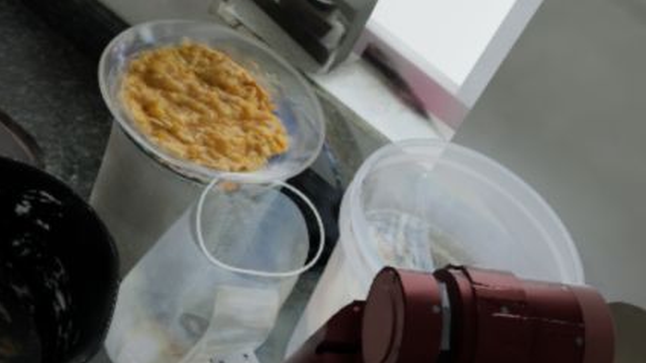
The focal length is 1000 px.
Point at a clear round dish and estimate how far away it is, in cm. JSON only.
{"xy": [125, 48], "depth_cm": 95.8}
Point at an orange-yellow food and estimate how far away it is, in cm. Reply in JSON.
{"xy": [221, 127], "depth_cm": 95.2}
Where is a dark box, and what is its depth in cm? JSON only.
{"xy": [329, 26], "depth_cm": 109.3}
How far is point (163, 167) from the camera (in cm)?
89.7
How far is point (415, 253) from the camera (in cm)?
101.3
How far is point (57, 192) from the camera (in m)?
0.87
